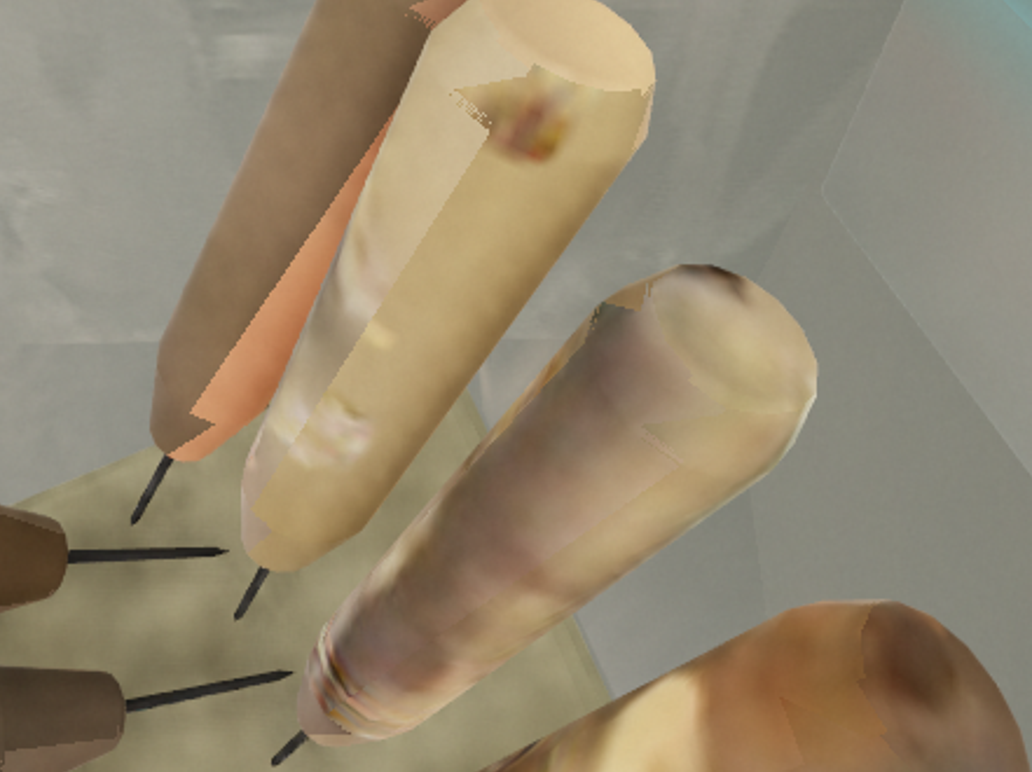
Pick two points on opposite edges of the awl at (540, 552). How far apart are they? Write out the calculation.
Physical span: about 1.8 cm
Edge pixels: (470, 454), (580, 608)
Span in the image = sqrt((580 - 470)^2 + (608 - 454)^2) = 189 px
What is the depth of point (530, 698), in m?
0.169
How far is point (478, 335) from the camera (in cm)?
9.4
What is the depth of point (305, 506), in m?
0.123
